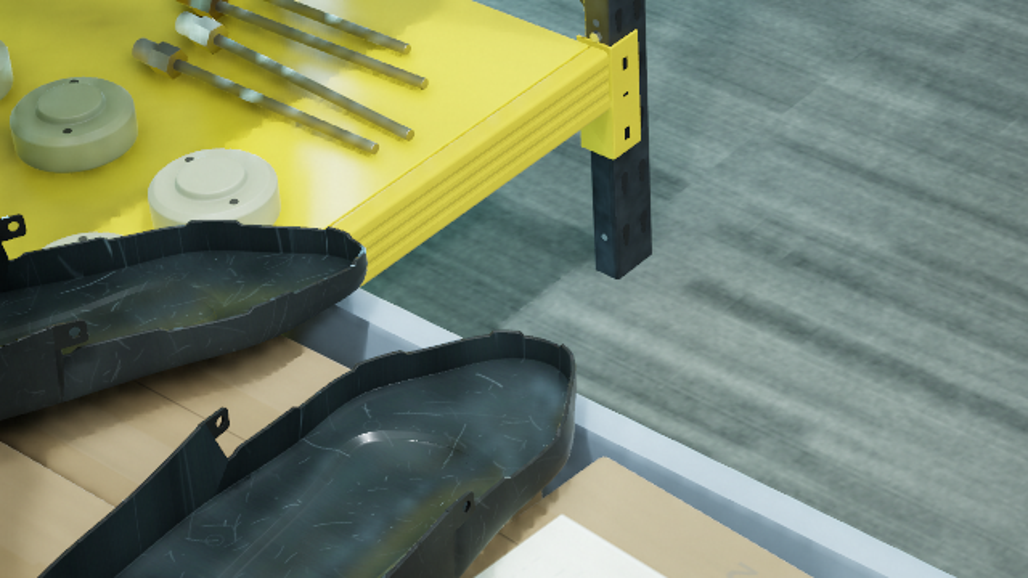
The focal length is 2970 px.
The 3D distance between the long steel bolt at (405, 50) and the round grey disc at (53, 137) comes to 0.28 m.
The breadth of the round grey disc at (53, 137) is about 0.09 m.
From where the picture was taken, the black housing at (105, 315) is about 1.49 m away.
